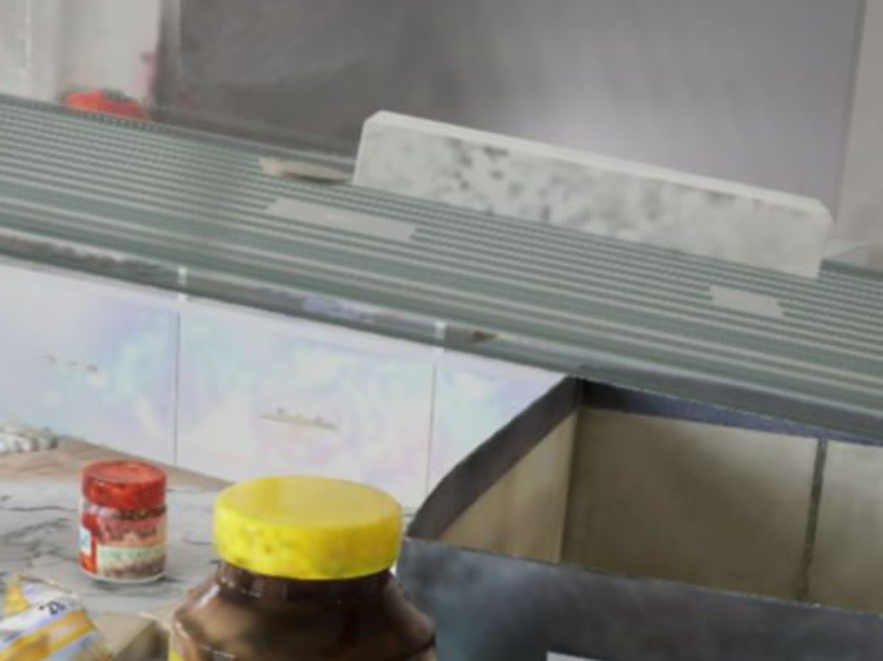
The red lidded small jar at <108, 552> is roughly 44 mm across.
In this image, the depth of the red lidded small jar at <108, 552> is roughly 920 mm.
